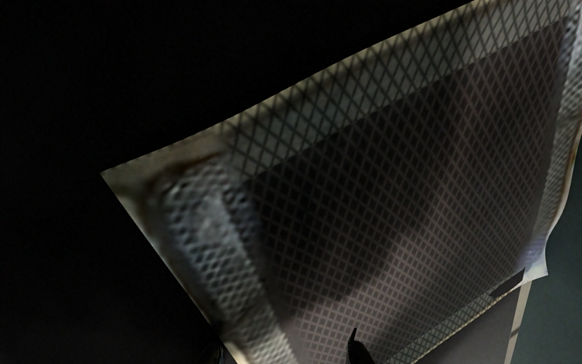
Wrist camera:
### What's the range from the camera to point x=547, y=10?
Somewhere near 3.7 inches.

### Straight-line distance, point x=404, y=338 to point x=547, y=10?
approx 4.9 inches

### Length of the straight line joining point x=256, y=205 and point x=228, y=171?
They're about 0.5 inches apart.

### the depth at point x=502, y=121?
That's 4.3 inches.

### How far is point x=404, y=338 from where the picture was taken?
5.9 inches.

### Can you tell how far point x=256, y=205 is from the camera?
Its depth is about 3.2 inches.

